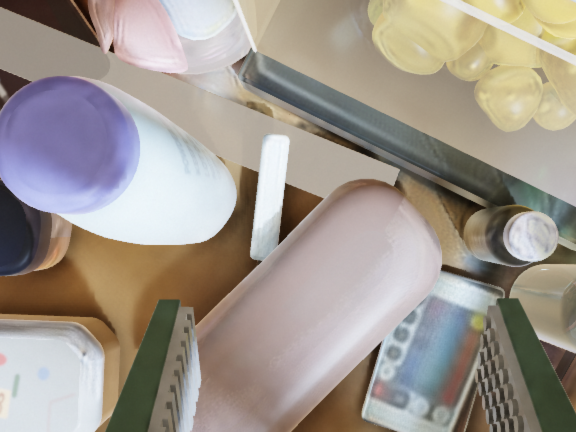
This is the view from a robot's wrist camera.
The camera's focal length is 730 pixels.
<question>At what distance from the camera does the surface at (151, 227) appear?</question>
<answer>~25.6 cm</answer>
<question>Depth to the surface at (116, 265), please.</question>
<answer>~38.5 cm</answer>
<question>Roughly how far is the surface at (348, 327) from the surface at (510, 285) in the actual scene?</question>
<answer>~9.7 cm</answer>
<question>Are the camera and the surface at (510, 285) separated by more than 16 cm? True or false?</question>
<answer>true</answer>
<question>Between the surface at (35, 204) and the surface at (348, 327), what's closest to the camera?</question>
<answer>the surface at (35, 204)</answer>
